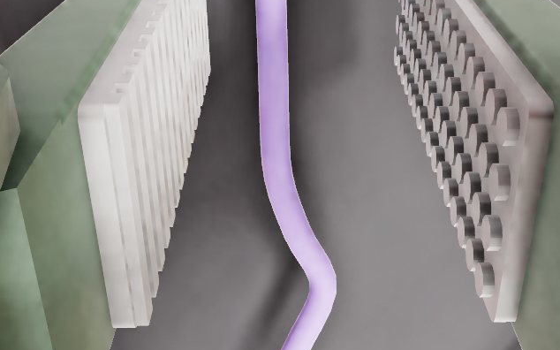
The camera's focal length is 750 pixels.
depth of the purple wire hanger at <320, 275>
Use centimeters. A rough figure will do.

14

depth of pixel <147, 72>
Use centimeters. A rough figure will do.

7

depth of pixel <173, 206>
Use centimeters. A rough figure will do.

8

depth of pixel <142, 163>
Use centimeters. A rough figure will do.

7

